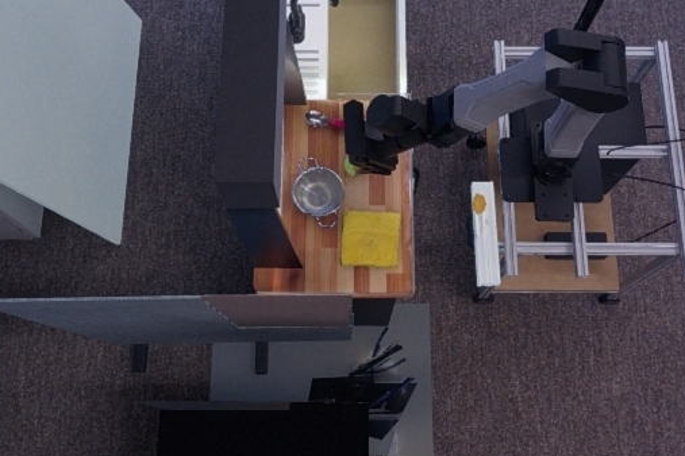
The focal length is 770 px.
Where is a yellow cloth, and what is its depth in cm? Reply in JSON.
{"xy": [374, 248], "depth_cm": 141.9}
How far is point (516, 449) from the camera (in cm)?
182.1
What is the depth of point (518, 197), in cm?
145.7
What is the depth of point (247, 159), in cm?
99.8
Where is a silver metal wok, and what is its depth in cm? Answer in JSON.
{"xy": [324, 185], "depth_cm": 146.3}
